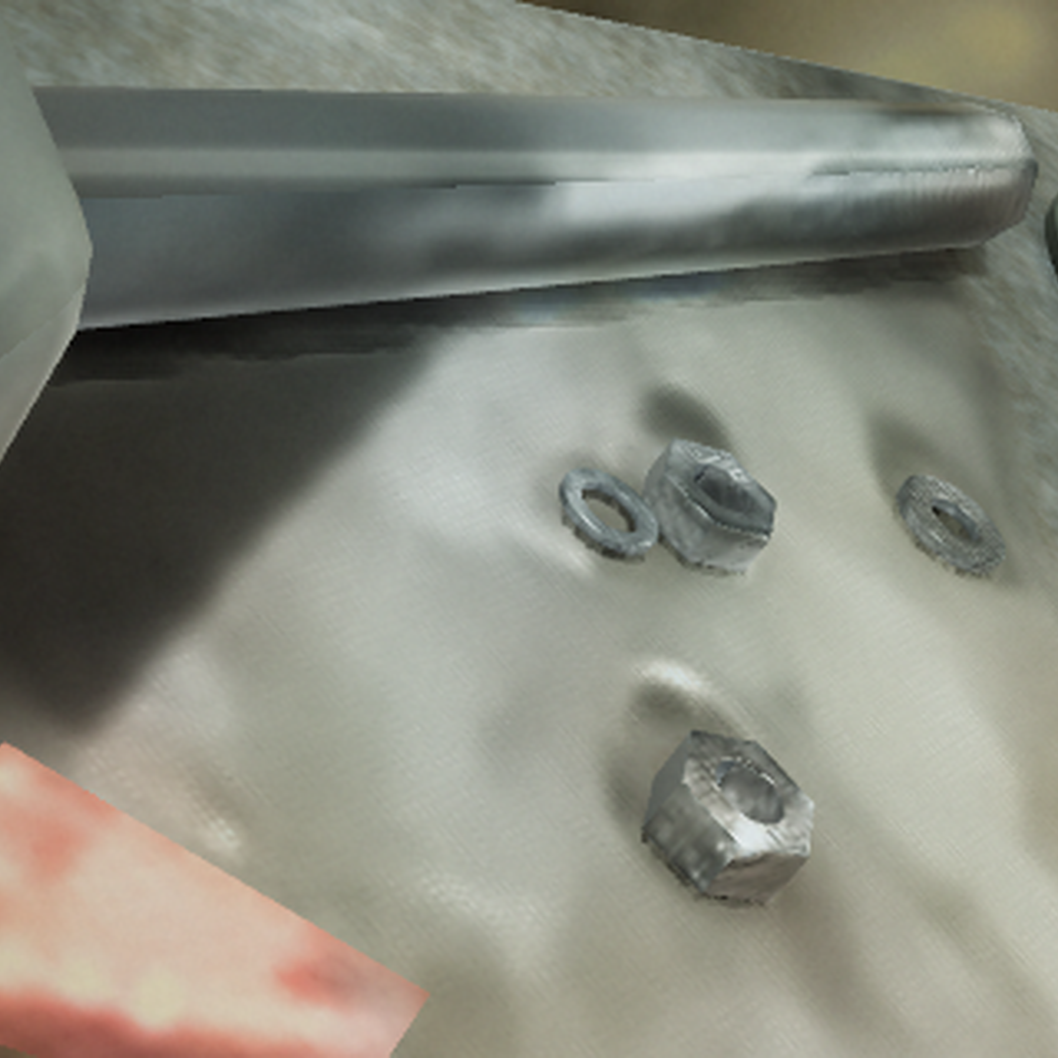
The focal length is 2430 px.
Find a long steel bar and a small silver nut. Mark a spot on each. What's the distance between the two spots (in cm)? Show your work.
Long steel bar: at (295, 193), depth ≈ 23.1 cm
Small silver nut: at (735, 838), depth ≈ 21.7 cm
Gap across the image ≈ 7.3 cm
Depth gap = 23.1 - 21.7 = 1.4 cm
Straight-line distance = sqrt(gap across the image^2 + depth gap^2) = sqrt(7.3^2 + 1.4^2) = 7.4 cm
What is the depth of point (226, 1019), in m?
0.160
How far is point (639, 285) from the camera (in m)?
0.306
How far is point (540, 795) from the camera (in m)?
0.218
